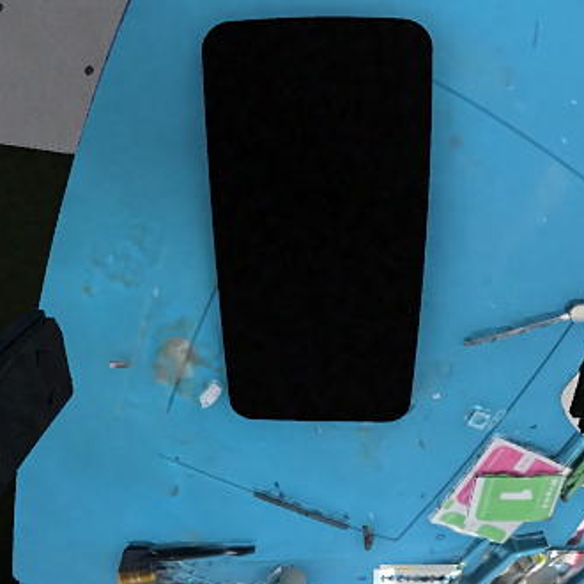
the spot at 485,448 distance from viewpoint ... 0.173 meters
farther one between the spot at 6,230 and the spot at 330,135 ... the spot at 6,230
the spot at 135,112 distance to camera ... 0.138 meters
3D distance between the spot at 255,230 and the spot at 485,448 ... 0.117 meters
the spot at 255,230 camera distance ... 0.141 meters
